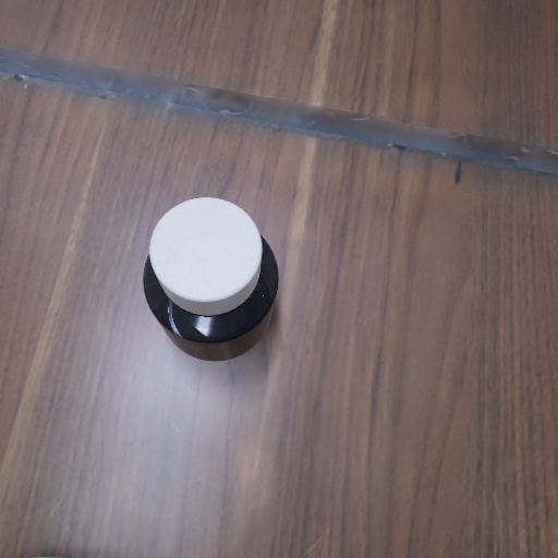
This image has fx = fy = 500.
Between point (97, 158) and point (20, 502), the more distant from the lens is point (97, 158).
From where the picture was taken, point (100, 159) is about 0.26 meters away.
Straight-line distance, point (434, 177) to point (100, 159): 0.18 meters.
Seen from the camera, of point (251, 493) and point (434, 177) the further one is point (434, 177).
The 3D distance between point (372, 107) and point (20, 502) comes to 0.26 meters.
Of point (434, 555) and point (372, 107), the more distant from the viewpoint is point (372, 107).
